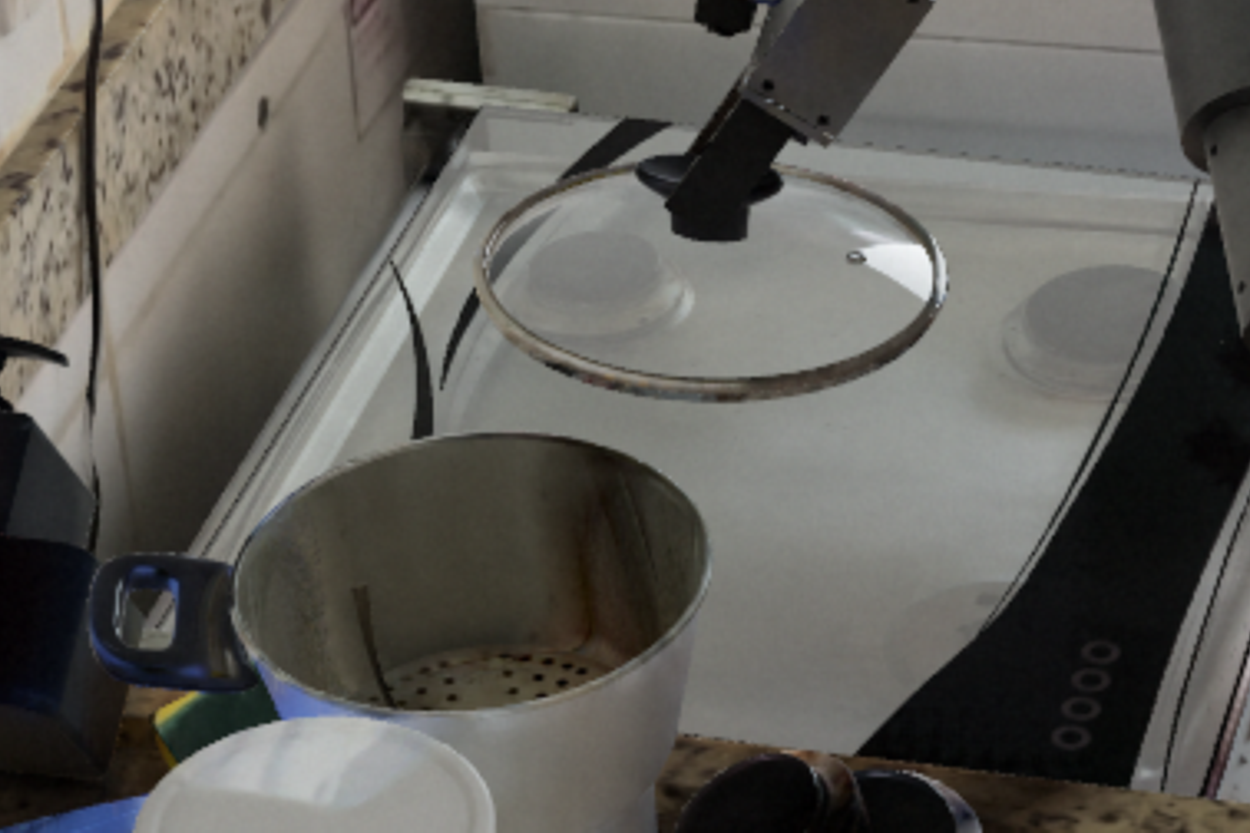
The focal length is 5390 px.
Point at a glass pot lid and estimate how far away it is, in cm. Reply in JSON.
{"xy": [560, 282], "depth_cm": 229.5}
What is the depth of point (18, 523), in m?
2.179
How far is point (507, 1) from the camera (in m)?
2.920
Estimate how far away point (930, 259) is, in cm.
232.3
